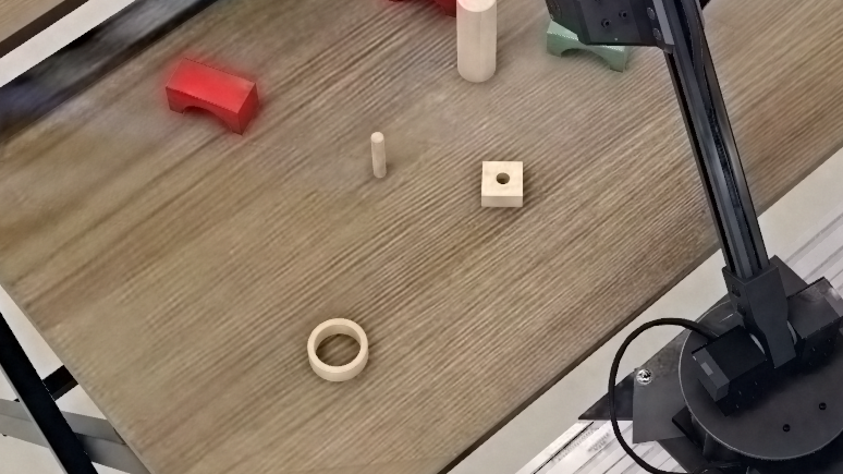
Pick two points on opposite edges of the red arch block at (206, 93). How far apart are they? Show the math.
Actual span ≈ 6.8 cm
Edge pixels: (168, 80), (255, 111)
Span in pixels = √((255 − 168)² + (111 − 80)²) = 92 px
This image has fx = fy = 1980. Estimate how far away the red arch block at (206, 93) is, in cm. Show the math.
Depth = focal length × actual span ÷ span in pixels = 1980 × 6.8 ÷ 92 = 146.3 cm
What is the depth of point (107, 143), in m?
1.45
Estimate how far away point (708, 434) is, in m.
1.23
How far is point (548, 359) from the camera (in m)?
1.34
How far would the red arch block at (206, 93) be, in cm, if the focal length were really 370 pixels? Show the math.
Depth = focal length × actual span ÷ span in pixels = 370 × 6.8 ÷ 92 = 27.3 cm
